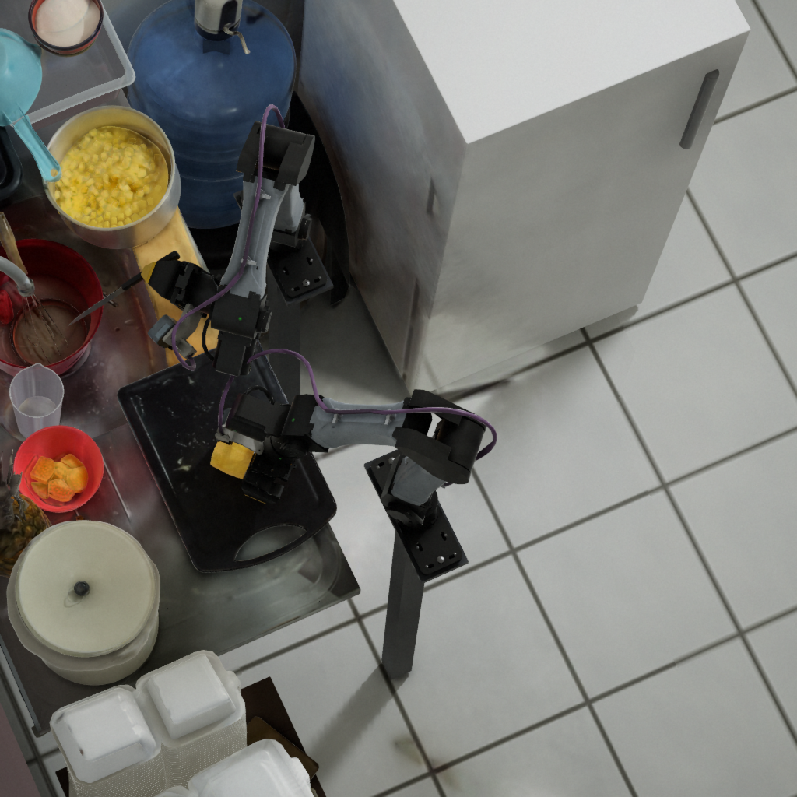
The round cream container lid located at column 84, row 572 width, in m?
0.2m
